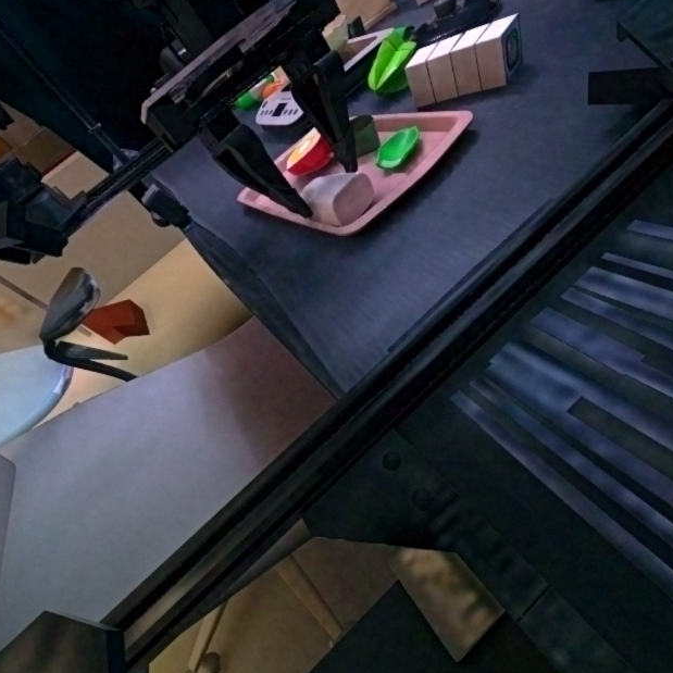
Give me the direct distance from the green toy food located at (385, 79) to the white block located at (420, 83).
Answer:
About 2.5 inches
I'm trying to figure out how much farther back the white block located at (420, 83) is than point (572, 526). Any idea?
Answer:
About 8.8 inches
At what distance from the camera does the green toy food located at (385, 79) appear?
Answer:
About 15.2 inches
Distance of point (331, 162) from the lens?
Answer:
About 14.7 inches
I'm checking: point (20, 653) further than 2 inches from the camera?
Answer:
Yes
